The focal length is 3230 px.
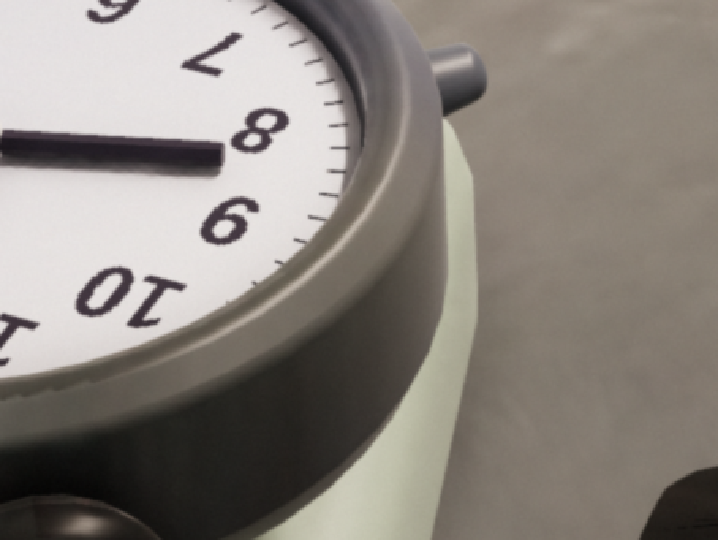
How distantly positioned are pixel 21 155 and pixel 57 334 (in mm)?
31

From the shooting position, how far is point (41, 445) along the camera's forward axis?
32.3 cm

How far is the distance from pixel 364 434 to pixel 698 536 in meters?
0.044

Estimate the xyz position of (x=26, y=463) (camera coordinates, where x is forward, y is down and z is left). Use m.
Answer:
(0.324, 0.019, 0.033)

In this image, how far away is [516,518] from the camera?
452 millimetres

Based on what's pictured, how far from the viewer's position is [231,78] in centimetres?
37.2

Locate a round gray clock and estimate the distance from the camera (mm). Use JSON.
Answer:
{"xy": [73, 368], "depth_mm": 326}

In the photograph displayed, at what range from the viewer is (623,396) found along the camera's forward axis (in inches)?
18.47

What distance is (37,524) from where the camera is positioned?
31.5 cm

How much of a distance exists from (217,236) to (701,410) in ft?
0.442

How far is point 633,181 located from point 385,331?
0.166m

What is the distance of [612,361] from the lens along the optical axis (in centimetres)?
47.5

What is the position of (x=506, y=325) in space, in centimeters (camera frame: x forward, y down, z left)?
(48.2, 0.8, -2.2)

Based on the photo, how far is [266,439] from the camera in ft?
1.103

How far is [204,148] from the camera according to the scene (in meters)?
0.357
